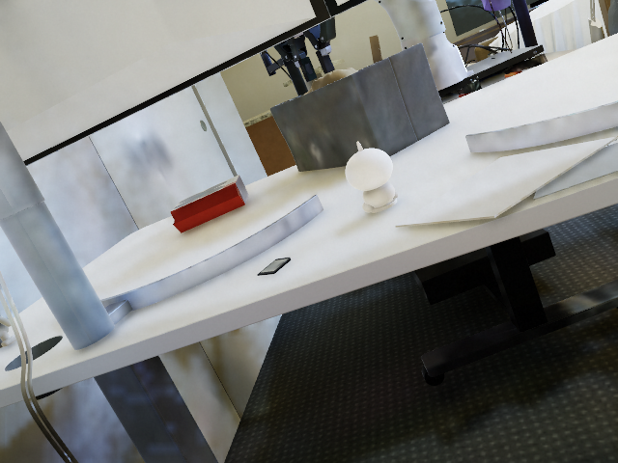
### Camera-to-small white figurine located at (377, 164) range (meters)? Round it.
0.51 m

### How far back from the lens is the grey box located at (413, 108) (meters)? Round it.
0.80 m

### quick check: the flat grey sheet located at (609, 163) or the spot at (445, 407) closer to cam?
the flat grey sheet located at (609, 163)

### Relative to the camera, is the spot at (462, 243) nearer than the spot at (172, 414)? (Y/N)
Y

